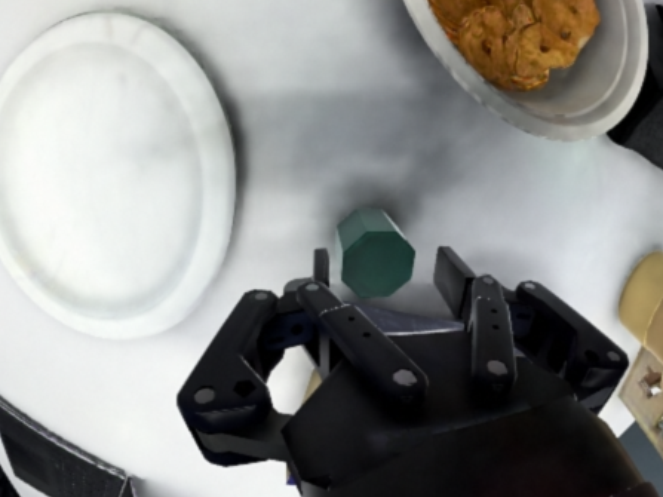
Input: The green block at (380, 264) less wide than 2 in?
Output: yes
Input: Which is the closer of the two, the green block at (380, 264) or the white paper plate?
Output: That would be the green block.
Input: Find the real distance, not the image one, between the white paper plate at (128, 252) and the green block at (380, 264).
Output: It's about 6.4 in.
